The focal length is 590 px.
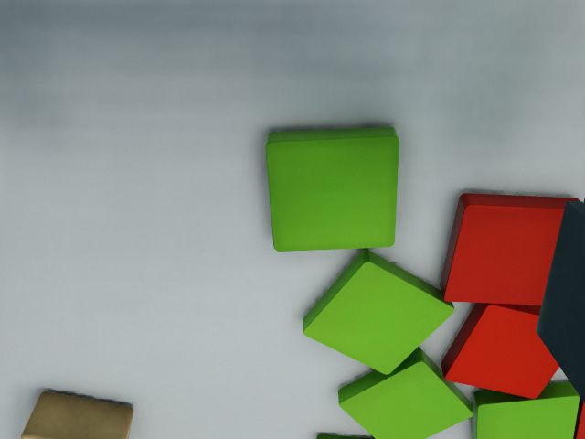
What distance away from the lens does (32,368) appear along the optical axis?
0.15 metres

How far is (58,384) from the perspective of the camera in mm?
156

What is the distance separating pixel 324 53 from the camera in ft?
0.36

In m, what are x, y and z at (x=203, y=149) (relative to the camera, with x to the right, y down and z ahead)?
(-0.018, -0.014, 0.119)

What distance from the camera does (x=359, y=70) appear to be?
11.1 cm

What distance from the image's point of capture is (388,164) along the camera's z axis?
11.5cm

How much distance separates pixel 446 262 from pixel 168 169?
64mm

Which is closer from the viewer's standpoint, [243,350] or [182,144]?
[182,144]

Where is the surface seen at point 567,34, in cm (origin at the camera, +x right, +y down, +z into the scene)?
(5.0, -3.3, 10.7)

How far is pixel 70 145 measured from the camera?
11.9cm

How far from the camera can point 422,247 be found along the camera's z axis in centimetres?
13.2

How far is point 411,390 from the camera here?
0.487 ft

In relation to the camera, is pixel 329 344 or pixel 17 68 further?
pixel 329 344

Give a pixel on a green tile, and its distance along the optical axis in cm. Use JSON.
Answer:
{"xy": [331, 169], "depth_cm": 11.6}

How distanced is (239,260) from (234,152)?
0.03 m

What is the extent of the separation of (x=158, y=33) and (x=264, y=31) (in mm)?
19

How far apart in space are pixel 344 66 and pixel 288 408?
95 mm
